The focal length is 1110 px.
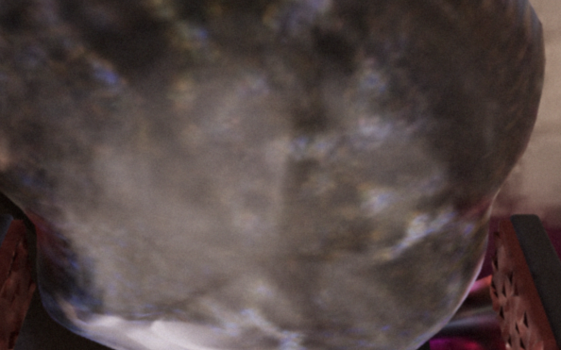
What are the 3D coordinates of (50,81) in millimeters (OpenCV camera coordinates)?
(-34, -14, 163)

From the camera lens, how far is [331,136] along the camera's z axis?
0.17m

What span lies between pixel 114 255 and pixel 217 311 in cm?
2.4

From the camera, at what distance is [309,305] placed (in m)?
0.20

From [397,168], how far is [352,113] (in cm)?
1.5

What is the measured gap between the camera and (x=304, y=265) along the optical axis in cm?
19.2

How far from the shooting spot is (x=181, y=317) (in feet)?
0.68

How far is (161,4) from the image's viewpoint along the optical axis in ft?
0.51

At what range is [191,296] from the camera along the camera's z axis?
0.20 m

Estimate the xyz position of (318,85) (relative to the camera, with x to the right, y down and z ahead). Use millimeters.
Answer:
(5, -13, 159)

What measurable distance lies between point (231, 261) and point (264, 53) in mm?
47

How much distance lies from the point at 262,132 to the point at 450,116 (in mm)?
29

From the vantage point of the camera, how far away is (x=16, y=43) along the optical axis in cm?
16.1

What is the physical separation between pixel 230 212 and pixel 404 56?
1.60 inches

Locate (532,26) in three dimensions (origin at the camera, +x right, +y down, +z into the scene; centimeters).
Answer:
(3.9, -2.3, 17.0)

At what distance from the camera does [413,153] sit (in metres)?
0.17

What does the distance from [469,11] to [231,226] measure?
0.05 metres

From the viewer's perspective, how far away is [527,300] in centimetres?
18.1

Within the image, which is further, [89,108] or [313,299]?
[313,299]
